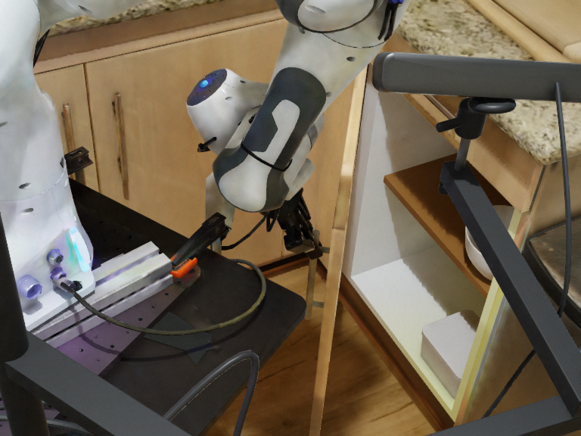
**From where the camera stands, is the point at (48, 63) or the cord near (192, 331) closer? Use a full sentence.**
The point at (48, 63) and the cord near (192, 331) differ in depth, and the closer of them is the cord near (192, 331).

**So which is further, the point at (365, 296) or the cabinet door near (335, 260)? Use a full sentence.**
Of the point at (365, 296) and the cabinet door near (335, 260), the more distant from the viewpoint is the point at (365, 296).

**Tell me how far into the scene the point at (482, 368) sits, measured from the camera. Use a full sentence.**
The distance between the lens and the point at (482, 368) is 1.6 metres.

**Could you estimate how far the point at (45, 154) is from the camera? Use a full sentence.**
From where the picture was taken, the point at (45, 154) is about 0.9 metres away.

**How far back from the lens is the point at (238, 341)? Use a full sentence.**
The camera is separated from the point at (238, 341) by 1.1 metres.

